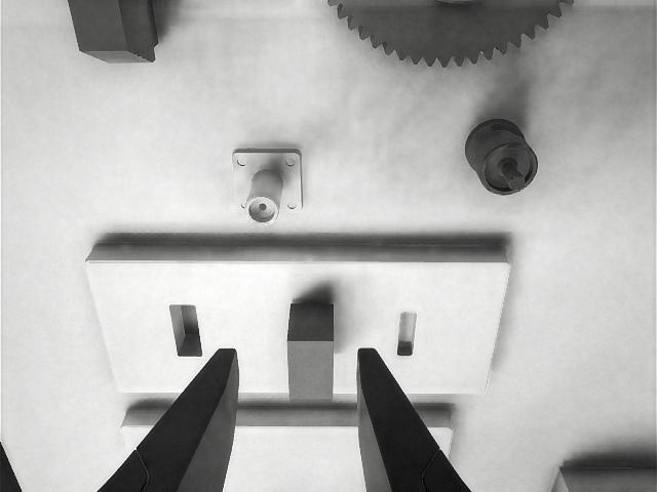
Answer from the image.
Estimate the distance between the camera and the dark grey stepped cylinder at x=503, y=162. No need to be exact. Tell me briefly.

Somewhere near 5 inches.

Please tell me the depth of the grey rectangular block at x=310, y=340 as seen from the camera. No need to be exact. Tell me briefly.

Roughly 6 inches.

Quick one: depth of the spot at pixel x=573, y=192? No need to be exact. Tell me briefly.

About 6 inches from the camera.

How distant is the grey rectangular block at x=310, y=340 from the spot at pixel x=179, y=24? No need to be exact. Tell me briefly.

It comes to 3 inches.

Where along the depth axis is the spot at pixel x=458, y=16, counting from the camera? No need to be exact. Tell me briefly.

5 inches or so.

